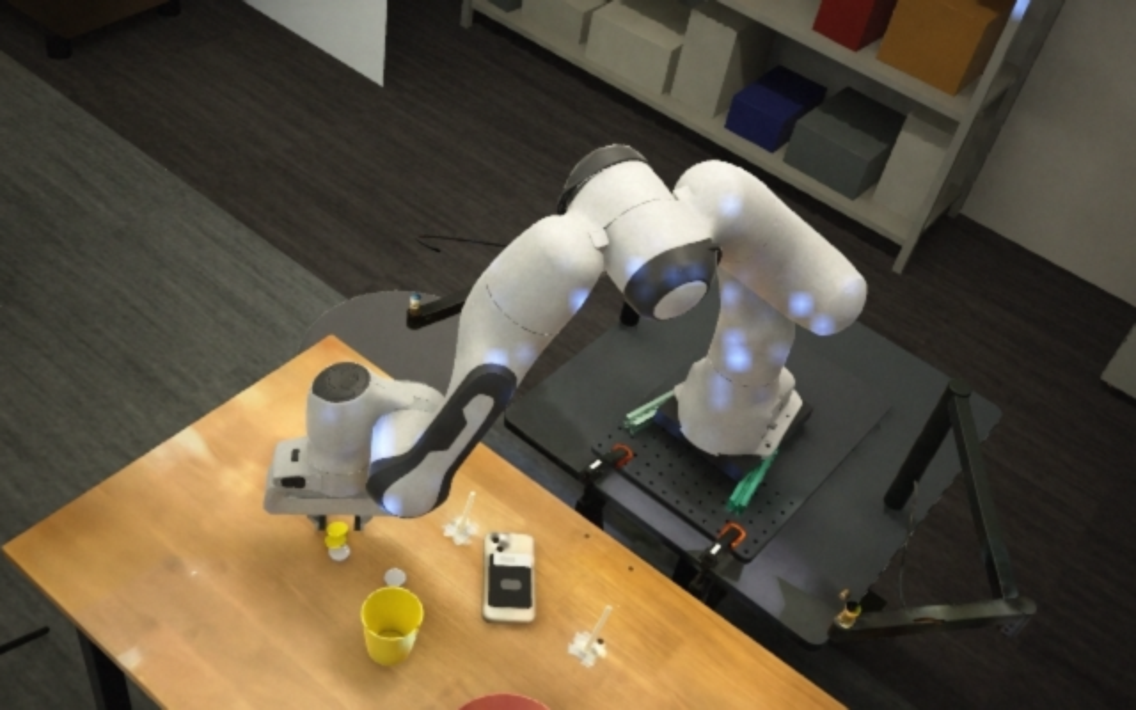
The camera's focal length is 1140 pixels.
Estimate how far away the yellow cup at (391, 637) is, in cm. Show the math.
Physical size ≈ 9.8 cm
Endpoints: (391, 587), (391, 665)
Size in the image = 665 − 587 = 78 px
Depth = focal length × physical size / size in the image = 1140 × 9.8 / 78 = 143.2 cm
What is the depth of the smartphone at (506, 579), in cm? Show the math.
Physical size ≈ 7.1 cm
Endpoints: (482, 579), (534, 579)
Size in the image = 534 − 482 = 52 px
Depth = focal length × physical size / size in the image = 1140 × 7.1 / 52 = 155.7 cm
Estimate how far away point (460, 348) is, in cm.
130.1
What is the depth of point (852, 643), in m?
2.507
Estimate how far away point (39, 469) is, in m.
2.491
